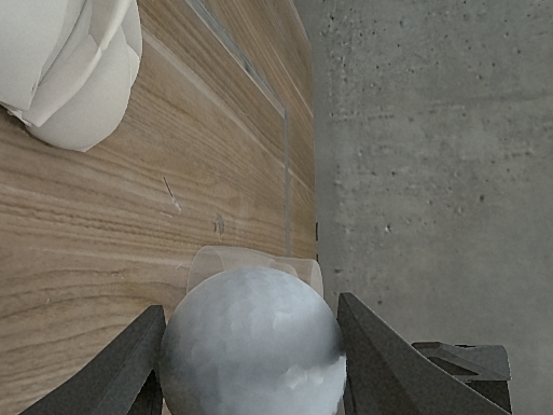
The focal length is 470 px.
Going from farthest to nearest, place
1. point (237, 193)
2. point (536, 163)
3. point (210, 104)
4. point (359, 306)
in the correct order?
point (536, 163) → point (237, 193) → point (210, 104) → point (359, 306)

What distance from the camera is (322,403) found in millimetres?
92

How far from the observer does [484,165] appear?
2.962ft

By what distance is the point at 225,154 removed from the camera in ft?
1.685

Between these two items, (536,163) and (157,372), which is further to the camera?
(536,163)

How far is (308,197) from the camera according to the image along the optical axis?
0.915 meters

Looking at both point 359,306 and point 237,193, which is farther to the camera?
point 237,193

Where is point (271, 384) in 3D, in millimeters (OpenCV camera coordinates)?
(-1, 33, 87)

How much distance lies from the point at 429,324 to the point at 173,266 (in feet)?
2.100

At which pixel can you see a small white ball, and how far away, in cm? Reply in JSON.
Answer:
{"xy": [253, 407], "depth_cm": 8.6}

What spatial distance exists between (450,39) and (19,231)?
940 millimetres

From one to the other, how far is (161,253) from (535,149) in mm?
777

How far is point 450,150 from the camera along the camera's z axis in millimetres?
925

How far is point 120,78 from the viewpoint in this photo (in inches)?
9.44

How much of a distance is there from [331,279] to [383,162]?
259 millimetres

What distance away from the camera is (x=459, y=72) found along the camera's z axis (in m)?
0.946

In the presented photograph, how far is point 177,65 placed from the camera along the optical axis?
41.5cm

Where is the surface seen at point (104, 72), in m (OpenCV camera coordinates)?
(-0.087, -0.068, 0.231)
